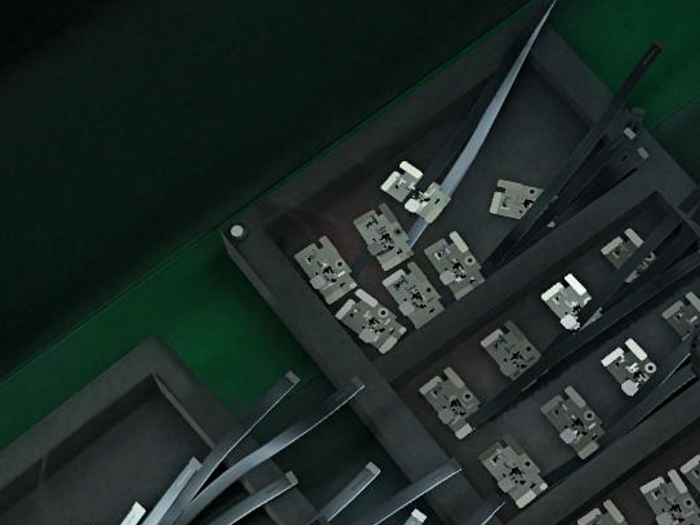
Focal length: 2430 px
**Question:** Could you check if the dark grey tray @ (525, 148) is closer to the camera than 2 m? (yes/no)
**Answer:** Yes

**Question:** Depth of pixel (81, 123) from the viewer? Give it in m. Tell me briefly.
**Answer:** Its depth is about 1.4 m.

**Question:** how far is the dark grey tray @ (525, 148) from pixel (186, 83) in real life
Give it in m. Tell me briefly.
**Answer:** It's about 0.2 m.

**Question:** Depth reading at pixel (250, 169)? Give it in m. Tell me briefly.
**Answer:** Approximately 1.4 m.

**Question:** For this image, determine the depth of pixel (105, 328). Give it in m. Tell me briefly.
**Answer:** Maybe 1.4 m.

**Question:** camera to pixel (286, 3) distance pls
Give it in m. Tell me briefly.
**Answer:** Approximately 1.4 m.

